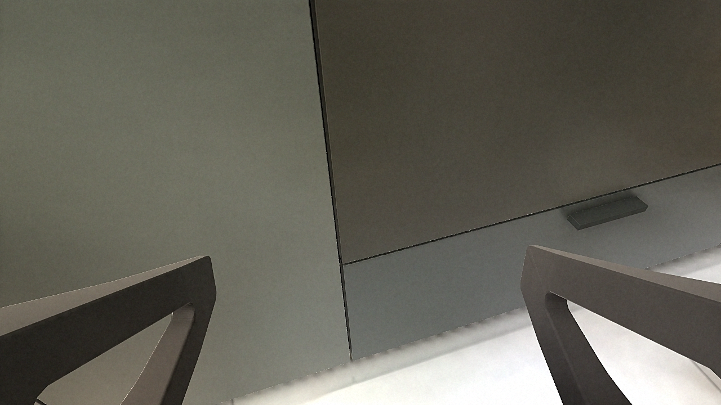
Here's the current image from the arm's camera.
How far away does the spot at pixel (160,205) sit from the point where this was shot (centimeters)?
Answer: 35.1 cm
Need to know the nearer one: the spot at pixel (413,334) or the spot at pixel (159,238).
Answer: The spot at pixel (159,238)
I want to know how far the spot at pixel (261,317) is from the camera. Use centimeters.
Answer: 50.8 cm
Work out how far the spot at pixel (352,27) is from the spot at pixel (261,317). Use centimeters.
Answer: 36.9 cm
